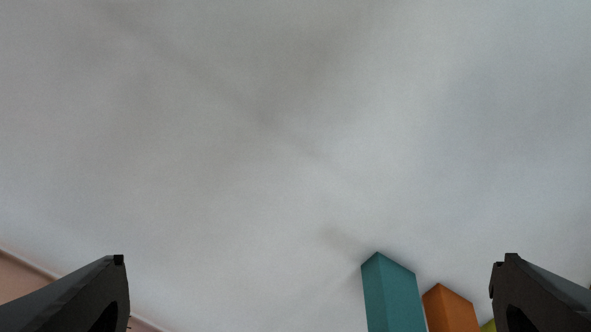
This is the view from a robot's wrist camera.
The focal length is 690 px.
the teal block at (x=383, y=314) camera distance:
345 millimetres
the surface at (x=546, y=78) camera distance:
317 millimetres
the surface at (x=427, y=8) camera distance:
297 millimetres
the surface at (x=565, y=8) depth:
297 millimetres
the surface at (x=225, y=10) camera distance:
297 millimetres
